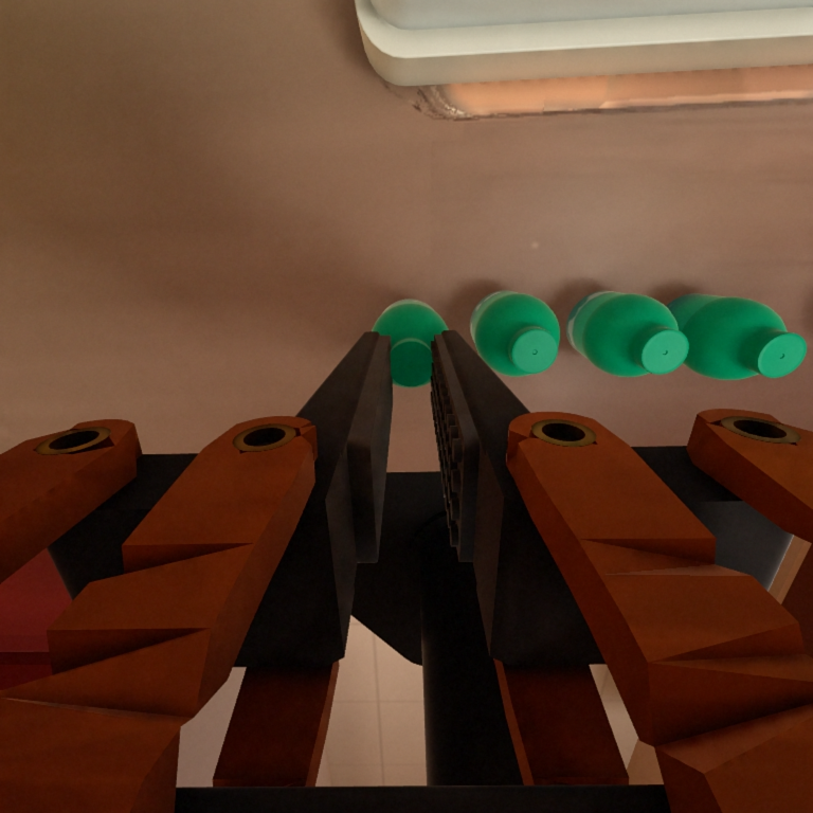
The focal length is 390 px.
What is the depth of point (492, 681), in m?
0.364
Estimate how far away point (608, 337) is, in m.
0.116
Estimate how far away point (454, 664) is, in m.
0.393
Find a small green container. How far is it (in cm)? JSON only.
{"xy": [651, 344], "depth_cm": 10.5}
